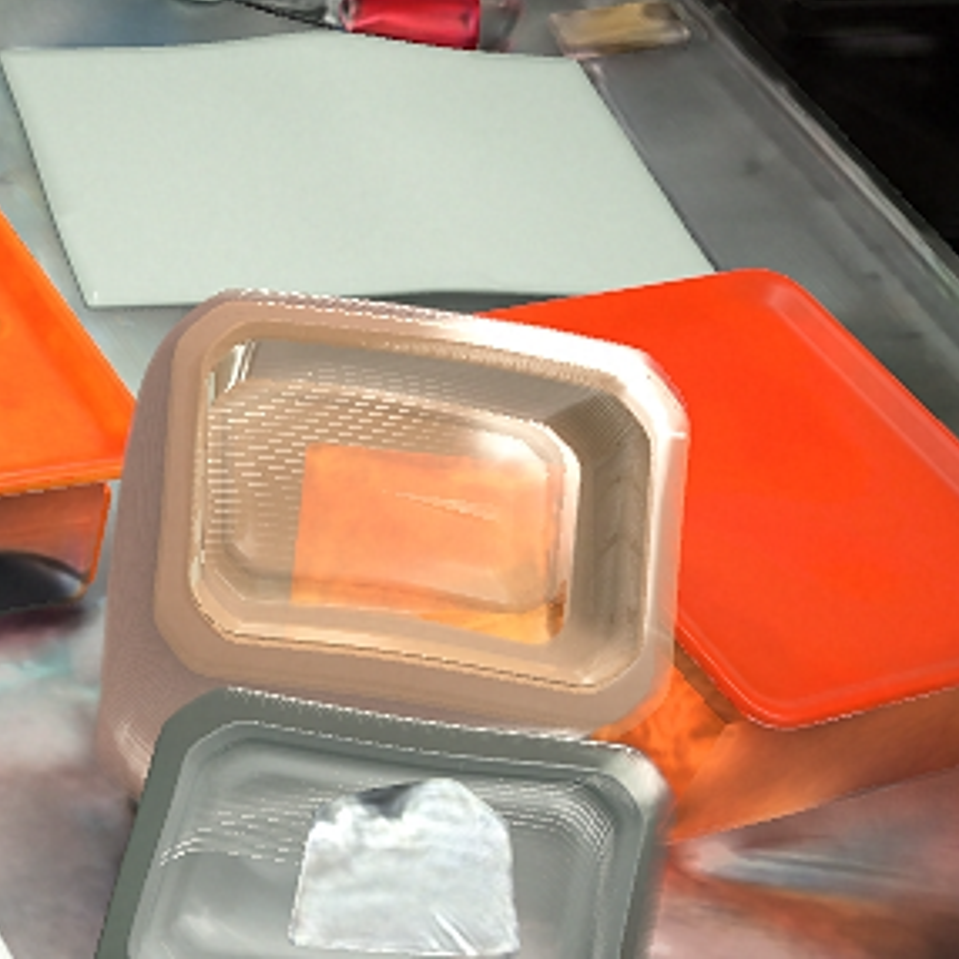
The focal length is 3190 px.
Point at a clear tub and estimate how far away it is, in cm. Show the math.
Position in the image: (635, 568)
Edges: (164, 475), (680, 554)
Size in pixels = sqrt((680 - 164)**2 + (554 - 475)**2) = 522 px
Real size ~ 20.4 cm
Depth = focal length * real size / size in pixels = 3190 * 20.4 / 522 = 124.7 cm
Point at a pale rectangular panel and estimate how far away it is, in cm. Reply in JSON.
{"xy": [246, 159], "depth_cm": 187.3}
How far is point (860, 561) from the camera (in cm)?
147.7
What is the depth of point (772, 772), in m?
1.446
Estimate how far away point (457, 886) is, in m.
1.230
